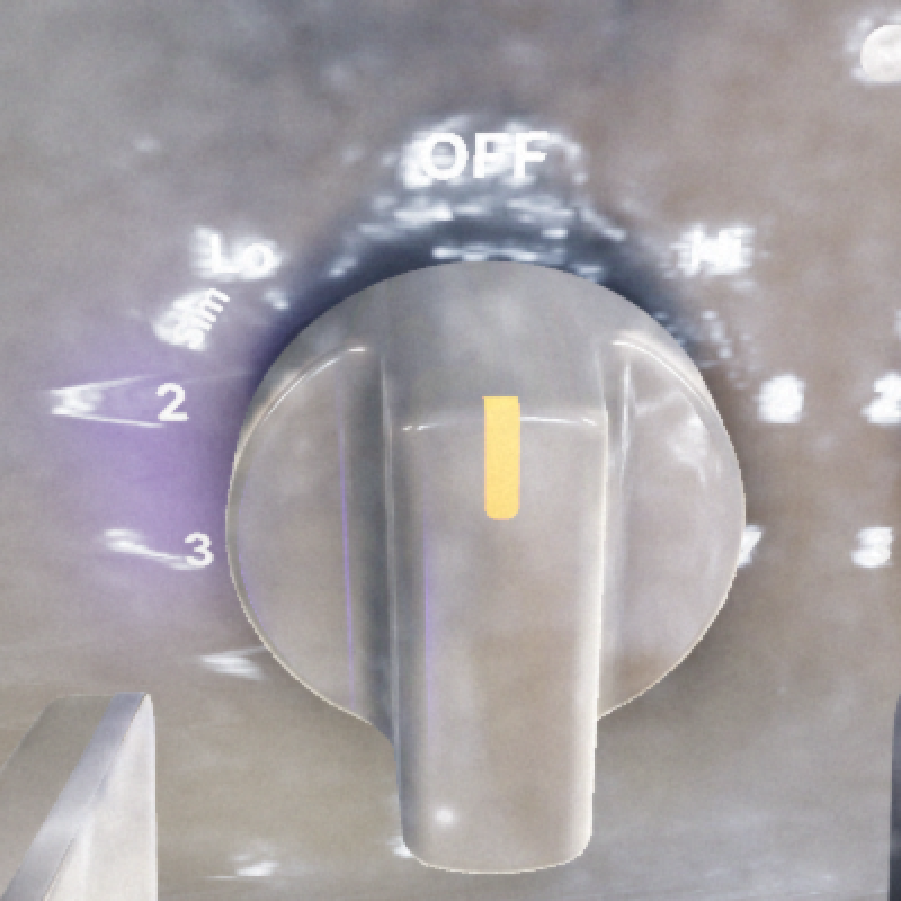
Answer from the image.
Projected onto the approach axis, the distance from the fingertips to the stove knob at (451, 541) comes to 35 millimeters.
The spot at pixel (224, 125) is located 79 millimeters from the end effector's fingertips.
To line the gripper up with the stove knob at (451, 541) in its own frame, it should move 3 millimeters to the left and 12 millimeters up.
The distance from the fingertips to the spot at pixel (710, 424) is 61 millimeters.
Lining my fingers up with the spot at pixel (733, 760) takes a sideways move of 33 millimeters to the right.
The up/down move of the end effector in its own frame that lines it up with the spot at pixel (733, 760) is 25 millimeters down.
